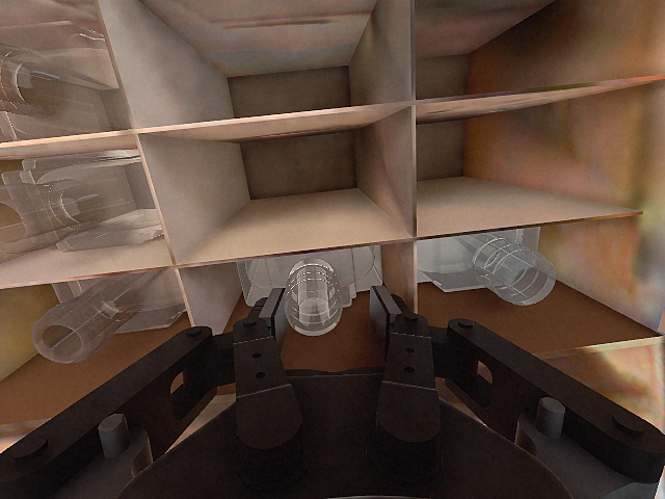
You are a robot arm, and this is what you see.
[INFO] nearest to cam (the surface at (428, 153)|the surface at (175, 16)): surface at (175, 16)
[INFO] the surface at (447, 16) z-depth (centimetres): 18
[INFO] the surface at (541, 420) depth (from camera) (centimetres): 7
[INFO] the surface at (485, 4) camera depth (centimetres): 17
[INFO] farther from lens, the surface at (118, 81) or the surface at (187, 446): surface at (118, 81)
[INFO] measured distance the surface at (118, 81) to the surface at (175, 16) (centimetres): 6
